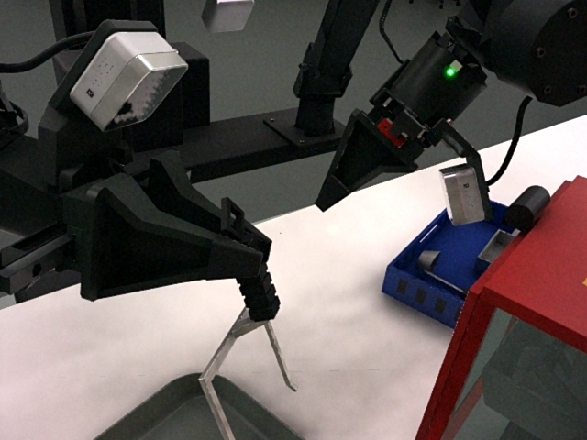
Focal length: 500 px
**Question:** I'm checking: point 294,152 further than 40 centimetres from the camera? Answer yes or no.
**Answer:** yes

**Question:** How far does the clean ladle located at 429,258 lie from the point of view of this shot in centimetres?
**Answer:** 50.5 centimetres

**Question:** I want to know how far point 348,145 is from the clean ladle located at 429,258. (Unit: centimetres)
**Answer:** 18.6 centimetres

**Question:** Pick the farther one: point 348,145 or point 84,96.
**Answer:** point 348,145

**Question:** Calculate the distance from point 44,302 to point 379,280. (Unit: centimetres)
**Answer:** 32.8 centimetres

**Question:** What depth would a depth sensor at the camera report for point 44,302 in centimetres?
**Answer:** 46.3 centimetres

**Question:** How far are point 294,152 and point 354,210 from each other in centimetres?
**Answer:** 24.1 centimetres

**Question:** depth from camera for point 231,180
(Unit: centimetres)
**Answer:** 215.9 centimetres

